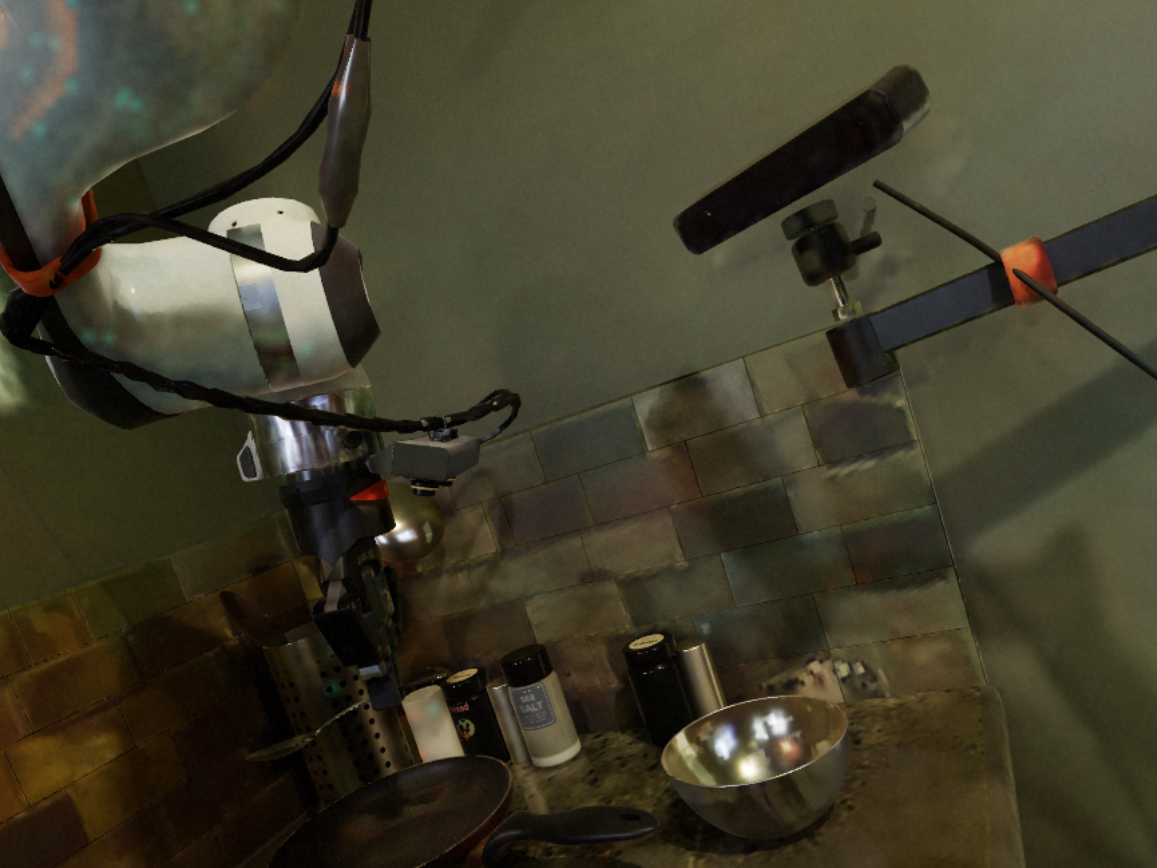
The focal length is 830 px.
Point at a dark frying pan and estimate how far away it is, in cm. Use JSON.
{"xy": [356, 860], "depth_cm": 67.9}
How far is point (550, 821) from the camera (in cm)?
53.7
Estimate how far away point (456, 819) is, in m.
0.693
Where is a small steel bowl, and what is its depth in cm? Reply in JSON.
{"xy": [729, 772], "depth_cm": 58.9}
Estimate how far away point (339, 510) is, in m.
0.565
